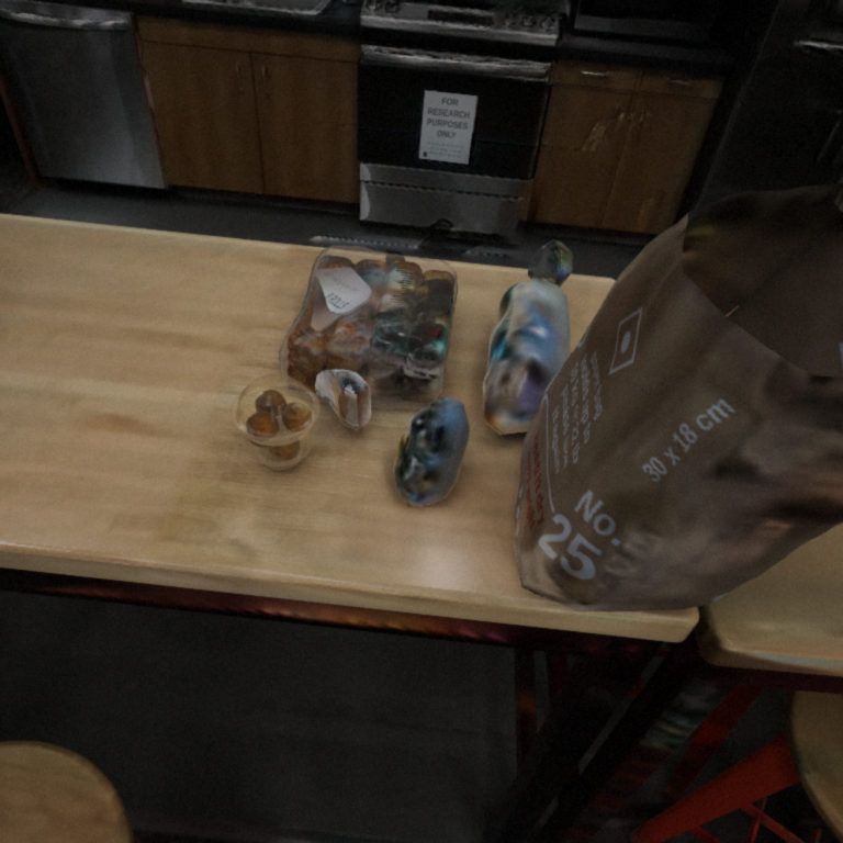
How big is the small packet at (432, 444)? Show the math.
Physical span ≈ 11.9 cm
Edge pixels: (414, 505), (447, 396)
Span in pixels = √((447 - 414)² + (505 - 396)²) = 114 px
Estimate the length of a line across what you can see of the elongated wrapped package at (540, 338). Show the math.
Physical span ≈ 9.7 cm
Edge pixels: (491, 331), (570, 343)
Span in pixels = √((570 - 491)² + (343 - 331)²) = 80 px
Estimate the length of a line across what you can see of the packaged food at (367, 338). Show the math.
Physical span ≈ 18.1 cm
Edge pixels: (290, 326), (447, 352)
Span in pixels = √((447 - 290)² + (352 - 326)²) = 159 px
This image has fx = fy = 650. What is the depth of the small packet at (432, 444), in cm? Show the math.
Distance from the camera = focal length × physical span / span in pixels = 650 × 11.9 / 114 = 67.9 cm
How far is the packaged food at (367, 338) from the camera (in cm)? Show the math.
Distance from the camera = focal length × physical span / span in pixels = 650 × 18.1 / 159 = 74.0 cm
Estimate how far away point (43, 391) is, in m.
0.74
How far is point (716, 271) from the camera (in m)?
0.50
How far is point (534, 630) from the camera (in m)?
0.66
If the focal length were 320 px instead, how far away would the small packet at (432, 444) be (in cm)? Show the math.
Distance from the camera = focal length × physical span / span in pixels = 320 × 11.9 / 114 = 33.4 cm
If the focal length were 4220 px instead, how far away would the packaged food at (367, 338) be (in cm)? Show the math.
Distance from the camera = focal length × physical span / span in pixels = 4220 × 18.1 / 159 = 480.4 cm
